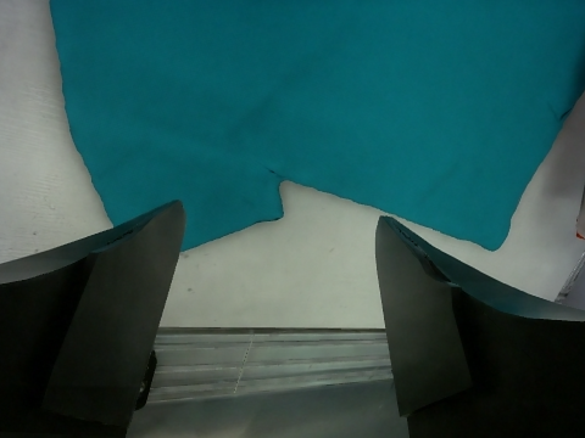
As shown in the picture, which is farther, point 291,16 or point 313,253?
point 313,253

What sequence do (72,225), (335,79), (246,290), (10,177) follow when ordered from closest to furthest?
(10,177), (72,225), (335,79), (246,290)

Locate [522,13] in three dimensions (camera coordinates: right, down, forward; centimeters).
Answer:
(24.7, -22.0, 40.0)

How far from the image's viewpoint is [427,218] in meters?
0.463

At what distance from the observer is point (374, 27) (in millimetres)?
350

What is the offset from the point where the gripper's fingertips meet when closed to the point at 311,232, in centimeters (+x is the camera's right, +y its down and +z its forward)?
(2.6, 2.0, 28.2)

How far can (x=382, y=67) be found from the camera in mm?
370

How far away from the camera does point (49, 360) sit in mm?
77

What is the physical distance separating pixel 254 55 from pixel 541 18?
328 millimetres

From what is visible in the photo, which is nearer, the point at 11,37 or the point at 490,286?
the point at 490,286

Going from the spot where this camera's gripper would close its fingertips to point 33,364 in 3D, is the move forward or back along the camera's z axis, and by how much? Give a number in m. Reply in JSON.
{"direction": "back", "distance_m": 0.066}

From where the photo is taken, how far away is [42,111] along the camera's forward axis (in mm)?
284

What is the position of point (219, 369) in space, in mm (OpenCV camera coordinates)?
(-84, 175, 449)

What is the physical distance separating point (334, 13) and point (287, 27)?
0.045 metres

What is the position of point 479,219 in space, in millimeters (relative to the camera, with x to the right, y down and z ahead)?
(253, 1, 506)

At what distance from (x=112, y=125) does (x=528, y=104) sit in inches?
18.48

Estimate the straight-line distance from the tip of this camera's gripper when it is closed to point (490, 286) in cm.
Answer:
7.8

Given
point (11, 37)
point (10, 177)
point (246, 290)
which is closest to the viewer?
point (11, 37)

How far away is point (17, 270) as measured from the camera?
7.7 centimetres

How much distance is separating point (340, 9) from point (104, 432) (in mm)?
341

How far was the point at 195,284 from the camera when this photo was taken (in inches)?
15.42

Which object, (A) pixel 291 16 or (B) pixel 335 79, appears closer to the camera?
(A) pixel 291 16

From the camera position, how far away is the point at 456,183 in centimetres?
46.9

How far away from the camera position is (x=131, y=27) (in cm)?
27.6

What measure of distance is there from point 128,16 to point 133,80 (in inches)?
1.69

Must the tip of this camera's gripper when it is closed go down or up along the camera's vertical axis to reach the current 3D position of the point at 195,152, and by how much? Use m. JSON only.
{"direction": "up", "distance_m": 0.052}

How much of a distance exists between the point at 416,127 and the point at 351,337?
0.948ft
